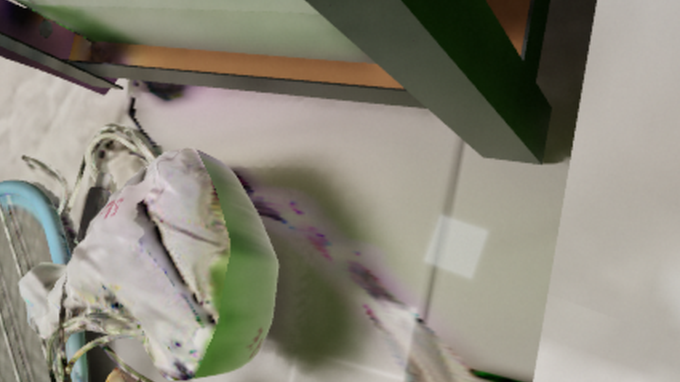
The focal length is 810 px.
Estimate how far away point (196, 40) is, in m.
0.506
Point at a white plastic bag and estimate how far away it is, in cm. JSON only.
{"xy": [165, 275], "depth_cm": 45.4}
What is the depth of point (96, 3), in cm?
46.3
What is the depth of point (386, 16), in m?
0.272
